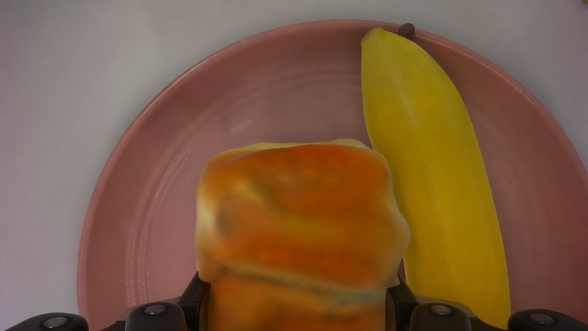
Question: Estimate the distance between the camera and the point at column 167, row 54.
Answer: Roughly 18.4cm.

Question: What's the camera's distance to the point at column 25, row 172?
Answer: Roughly 18.8cm.

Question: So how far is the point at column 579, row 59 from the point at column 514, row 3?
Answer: Roughly 3.7cm.

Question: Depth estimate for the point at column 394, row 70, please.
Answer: Roughly 14.4cm.

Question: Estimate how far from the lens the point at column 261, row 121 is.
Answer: Roughly 18.1cm.

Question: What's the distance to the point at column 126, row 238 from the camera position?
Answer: Roughly 17.5cm.

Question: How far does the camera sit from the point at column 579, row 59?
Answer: Roughly 18.5cm.

